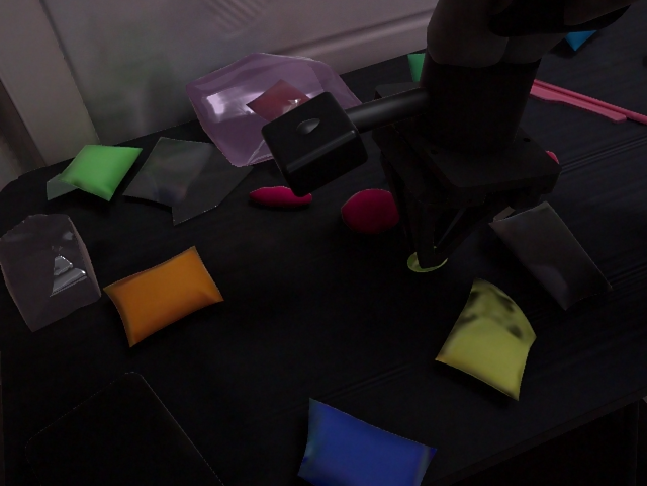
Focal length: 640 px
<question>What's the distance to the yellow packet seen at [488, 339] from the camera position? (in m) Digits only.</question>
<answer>0.370</answer>
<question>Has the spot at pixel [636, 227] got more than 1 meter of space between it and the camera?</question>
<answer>no</answer>
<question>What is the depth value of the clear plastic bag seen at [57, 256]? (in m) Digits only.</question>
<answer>0.432</answer>
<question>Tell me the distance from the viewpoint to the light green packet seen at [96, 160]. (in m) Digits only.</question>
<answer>0.508</answer>
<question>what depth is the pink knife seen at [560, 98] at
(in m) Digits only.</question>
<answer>0.540</answer>
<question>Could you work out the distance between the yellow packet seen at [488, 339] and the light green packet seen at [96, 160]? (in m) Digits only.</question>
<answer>0.332</answer>
